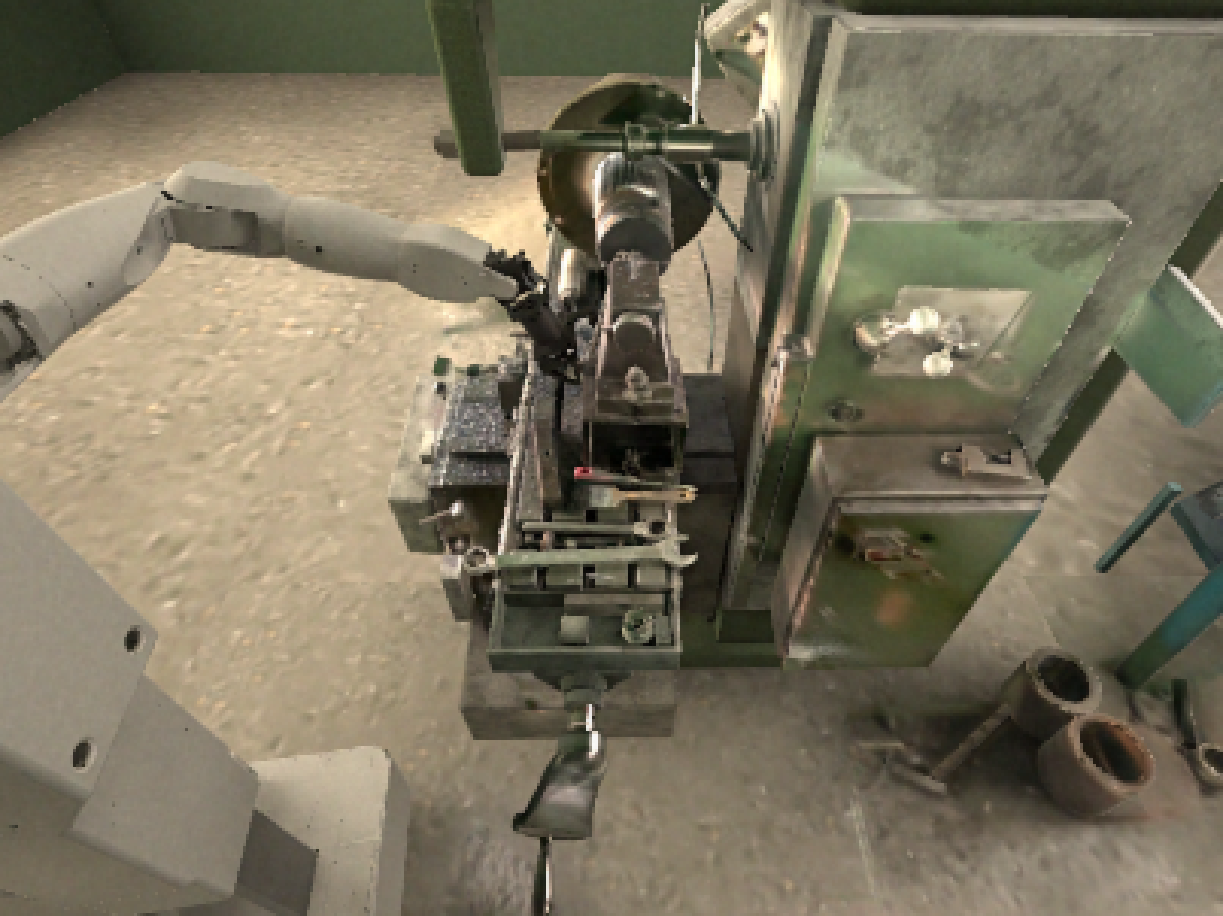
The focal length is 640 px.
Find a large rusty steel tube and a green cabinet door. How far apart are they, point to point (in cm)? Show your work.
Large rusty steel tube: pixel (1100, 784), depth ≈ 145.9 cm
Green cabinet door: pixel (893, 602), depth ≈ 119.3 cm
Difference in the image plane ≈ 75.7 cm
Depth difference = 145.9 - 119.3 = 26.6 cm
Distance = √(difference in the image plane² + depth difference²) = √(75.7² + 26.6²) = 80.2 cm
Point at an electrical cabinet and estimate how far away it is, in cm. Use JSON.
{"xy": [860, 459], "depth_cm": 106.2}
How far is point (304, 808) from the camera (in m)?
1.33
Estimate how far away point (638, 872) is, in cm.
146.2
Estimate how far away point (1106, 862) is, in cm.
148.8
